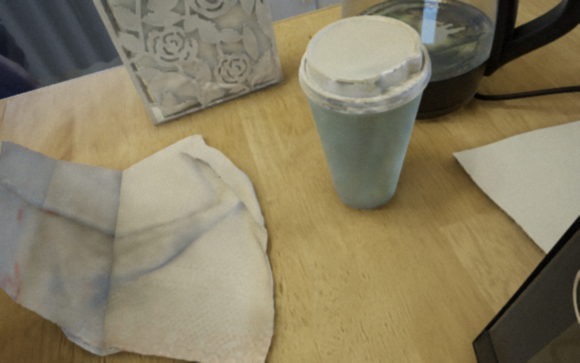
[request] Ranking the surface at (158, 122) and the white towel at (204, 232) by distance from the camera, which comes out farther?
(1) the white towel at (204, 232) (2) the surface at (158, 122)
[reply] 2
[request] Distance, the power cord at (497, 98) to the white towel at (204, 232)?
(1) 61 centimeters (2) 118 centimeters (3) 32 centimeters
[reply] 3
[request] Is the distance from the camera to the green cup at (363, 147) smaller than the distance from the camera to the power cord at (497, 98)?
(1) No (2) Yes
[reply] 2
[request] Please tell me the depth of the napkin holder at (237, 14) as seen from the camera.
(1) 46 centimeters (2) 32 centimeters
[reply] 1
[request] Which is nearer to us in this shot, the surface at (428, 159) or the surface at (145, 114)?
(1) the surface at (428, 159) (2) the surface at (145, 114)
[reply] 1
[request] Find out if the surface at (531, 64) is farther than 70 centimeters from the camera
(1) No (2) Yes
[reply] 1
[request] Does the gap between the lens and the surface at (392, 77) exceed 10 centimeters?
(1) No (2) Yes
[reply] 2
